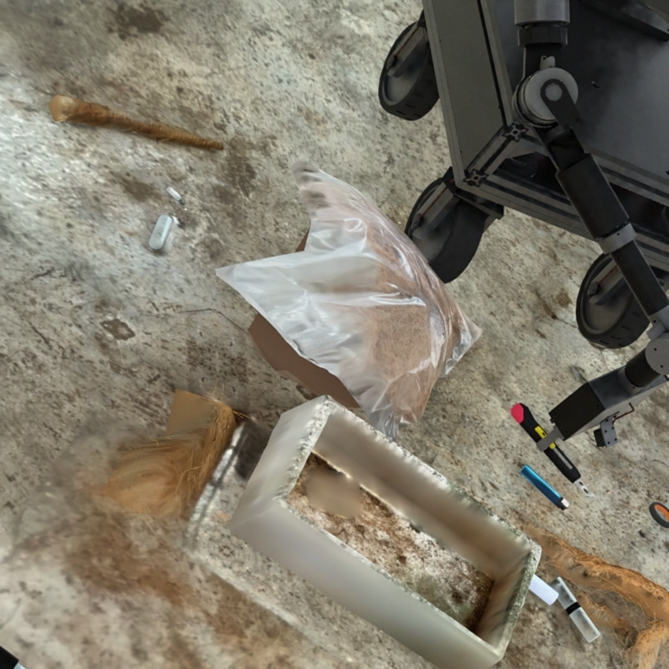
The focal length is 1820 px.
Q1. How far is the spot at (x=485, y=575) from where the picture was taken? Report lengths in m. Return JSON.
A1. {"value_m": 2.28}

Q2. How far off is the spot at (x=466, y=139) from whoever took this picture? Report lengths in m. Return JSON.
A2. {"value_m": 2.39}

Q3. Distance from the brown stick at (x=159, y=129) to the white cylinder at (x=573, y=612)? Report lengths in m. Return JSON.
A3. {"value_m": 0.85}

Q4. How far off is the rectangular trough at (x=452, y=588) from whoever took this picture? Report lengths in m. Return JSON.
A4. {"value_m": 2.23}

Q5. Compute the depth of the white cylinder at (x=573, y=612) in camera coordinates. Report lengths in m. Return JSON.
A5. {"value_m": 2.33}

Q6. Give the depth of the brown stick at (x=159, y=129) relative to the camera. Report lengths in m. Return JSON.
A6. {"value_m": 2.49}

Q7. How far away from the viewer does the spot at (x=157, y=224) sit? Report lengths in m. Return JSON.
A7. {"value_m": 2.37}

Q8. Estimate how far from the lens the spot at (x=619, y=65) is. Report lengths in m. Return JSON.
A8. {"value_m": 2.53}

